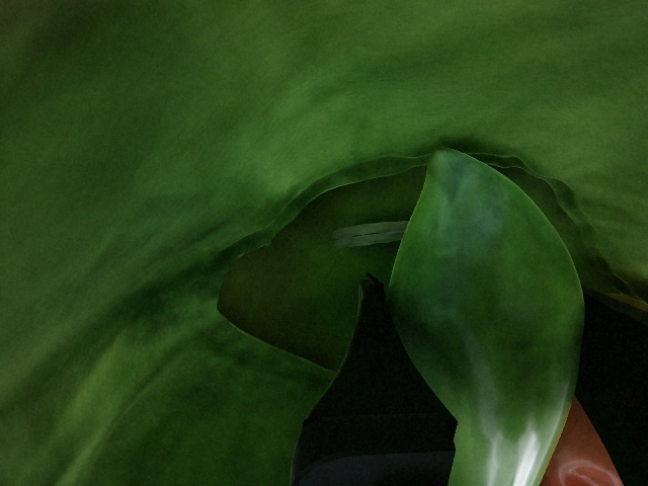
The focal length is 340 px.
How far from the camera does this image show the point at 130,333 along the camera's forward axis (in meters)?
0.078

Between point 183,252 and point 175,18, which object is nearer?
point 175,18

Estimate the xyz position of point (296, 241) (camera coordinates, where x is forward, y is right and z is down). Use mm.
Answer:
(132, -11, -1)

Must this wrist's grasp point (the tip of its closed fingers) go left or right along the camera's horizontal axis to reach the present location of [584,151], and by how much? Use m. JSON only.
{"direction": "right", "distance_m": 0.021}

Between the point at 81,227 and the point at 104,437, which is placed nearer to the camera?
the point at 81,227

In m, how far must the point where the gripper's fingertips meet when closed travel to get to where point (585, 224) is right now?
0.056

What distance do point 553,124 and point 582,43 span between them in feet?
0.125

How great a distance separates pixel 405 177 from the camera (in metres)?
0.130

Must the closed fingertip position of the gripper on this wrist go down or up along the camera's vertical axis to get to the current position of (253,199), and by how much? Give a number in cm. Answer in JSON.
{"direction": "up", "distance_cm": 2.8}

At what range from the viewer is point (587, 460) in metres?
0.110

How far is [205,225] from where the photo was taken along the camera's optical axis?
0.070 metres

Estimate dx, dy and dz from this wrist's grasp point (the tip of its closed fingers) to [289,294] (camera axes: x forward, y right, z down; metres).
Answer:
(0.017, -0.059, 0.002)

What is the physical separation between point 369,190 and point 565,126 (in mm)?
64

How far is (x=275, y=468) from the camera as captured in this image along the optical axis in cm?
10.3

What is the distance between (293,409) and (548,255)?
9.3 cm

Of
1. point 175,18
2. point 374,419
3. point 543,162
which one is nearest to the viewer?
point 175,18

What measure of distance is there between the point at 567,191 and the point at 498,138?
0.043 metres

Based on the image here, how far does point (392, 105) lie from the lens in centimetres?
7.4

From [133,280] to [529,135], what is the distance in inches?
3.97

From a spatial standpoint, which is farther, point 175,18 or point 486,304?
point 486,304

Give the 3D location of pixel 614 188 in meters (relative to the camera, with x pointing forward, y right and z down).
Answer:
(0.098, 0.083, -0.015)

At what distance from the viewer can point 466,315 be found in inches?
3.20

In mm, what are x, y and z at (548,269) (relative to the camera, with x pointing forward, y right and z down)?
(82, 54, 6)

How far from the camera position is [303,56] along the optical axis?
0.047m

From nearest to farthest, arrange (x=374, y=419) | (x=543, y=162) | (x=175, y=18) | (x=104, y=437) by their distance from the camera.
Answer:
(x=175, y=18)
(x=374, y=419)
(x=104, y=437)
(x=543, y=162)

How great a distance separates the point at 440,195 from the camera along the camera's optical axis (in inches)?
3.40

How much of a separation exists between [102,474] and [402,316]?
2.99 inches
